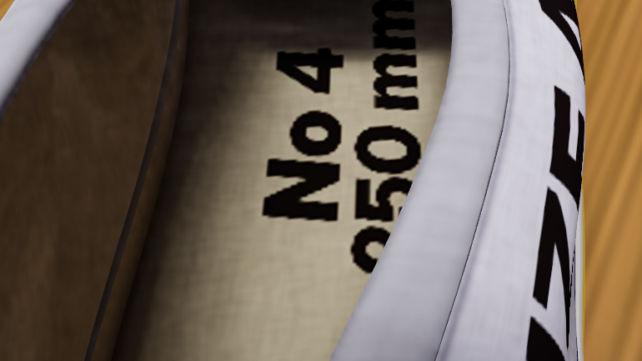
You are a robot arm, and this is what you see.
<question>Could you tell me how far apart the spot at column 436, row 41 and the spot at column 525, row 67 really are, in cm?</question>
<answer>about 4.5 centimetres</answer>
<question>What distance is the spot at column 59, row 228 from the camera at, in cm?</question>
<answer>about 8.1 centimetres</answer>
<question>So how far away from us is the spot at column 559, row 154 in this picture, in cm?</question>
<answer>about 6.3 centimetres</answer>
<question>What distance separates the spot at column 233, row 104 from the camera, in cm?</question>
<answer>about 11.1 centimetres</answer>
<question>So how far away from us is the spot at column 42, row 117 in this picture, in cm?</question>
<answer>about 7.7 centimetres</answer>
<question>Could you check which is nearer to the camera, the spot at column 28, row 216 or the spot at column 436, row 41?</question>
<answer>the spot at column 28, row 216</answer>
<question>how far between the spot at column 42, row 117 and the spot at column 559, row 154
Answer in cm.</question>
<answer>about 5.3 centimetres</answer>
